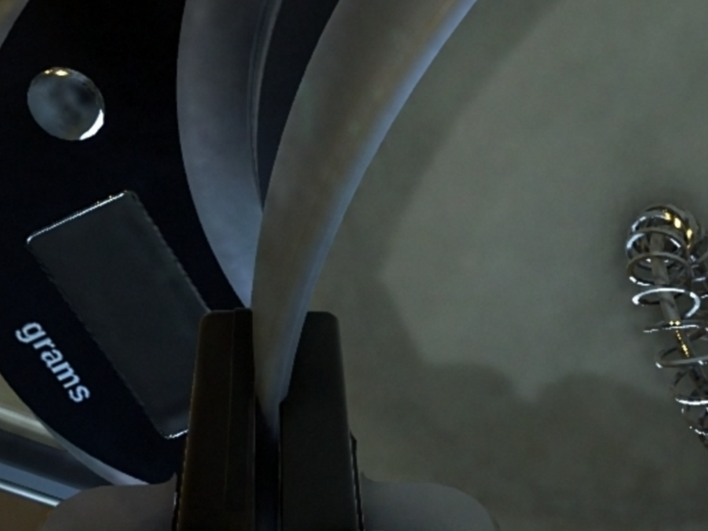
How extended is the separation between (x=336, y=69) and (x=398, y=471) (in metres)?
0.097

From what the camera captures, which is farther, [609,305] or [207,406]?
[609,305]

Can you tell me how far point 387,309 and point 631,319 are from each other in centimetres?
4.4

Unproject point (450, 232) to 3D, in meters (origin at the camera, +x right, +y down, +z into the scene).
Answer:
(0.015, -0.005, 0.171)

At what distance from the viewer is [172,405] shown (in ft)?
0.697

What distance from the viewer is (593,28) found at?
15.8 cm

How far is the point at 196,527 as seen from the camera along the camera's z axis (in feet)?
0.290

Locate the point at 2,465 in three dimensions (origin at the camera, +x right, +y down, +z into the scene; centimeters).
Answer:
(-29.1, 16.6, 86.4)

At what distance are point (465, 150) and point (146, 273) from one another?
2.65 inches

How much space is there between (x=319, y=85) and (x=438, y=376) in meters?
0.085

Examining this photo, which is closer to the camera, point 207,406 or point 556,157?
point 207,406

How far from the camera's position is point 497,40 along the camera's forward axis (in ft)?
0.512

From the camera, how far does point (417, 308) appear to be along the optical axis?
0.177 m

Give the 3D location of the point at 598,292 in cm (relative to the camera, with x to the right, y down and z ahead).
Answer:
(4.1, 0.5, 18.3)

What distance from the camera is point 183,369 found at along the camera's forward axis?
20.8 cm

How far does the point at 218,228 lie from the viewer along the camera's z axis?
0.637 feet

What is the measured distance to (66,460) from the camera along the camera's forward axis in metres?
0.914

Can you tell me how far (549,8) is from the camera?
0.509ft

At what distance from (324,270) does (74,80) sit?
0.054 metres
